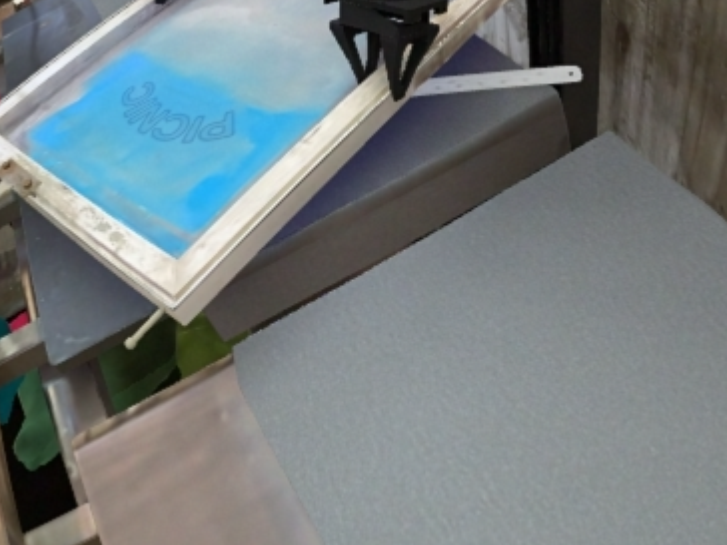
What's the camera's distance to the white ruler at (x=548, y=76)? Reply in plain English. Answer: From the lens, the white ruler at (x=548, y=76) is about 733mm away.
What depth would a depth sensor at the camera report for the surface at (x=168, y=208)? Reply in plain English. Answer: Looking through the camera, the surface at (x=168, y=208) is about 619mm away.
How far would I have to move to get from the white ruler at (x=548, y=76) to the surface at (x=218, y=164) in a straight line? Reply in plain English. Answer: The distance from the white ruler at (x=548, y=76) to the surface at (x=218, y=164) is 381mm.
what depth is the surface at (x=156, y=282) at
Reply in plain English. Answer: The camera is separated from the surface at (x=156, y=282) by 535mm.
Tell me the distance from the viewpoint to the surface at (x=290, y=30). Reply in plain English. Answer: Seen from the camera, the surface at (x=290, y=30) lies at a depth of 767mm.
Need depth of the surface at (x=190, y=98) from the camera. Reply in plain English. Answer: The distance between the lens and the surface at (x=190, y=98) is 723mm.
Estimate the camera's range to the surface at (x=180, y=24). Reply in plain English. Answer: From where the picture was taken, the surface at (x=180, y=24) is about 838mm away.
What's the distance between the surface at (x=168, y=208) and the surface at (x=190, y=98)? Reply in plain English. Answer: The vector from the surface at (x=168, y=208) to the surface at (x=190, y=98) has a length of 169mm.
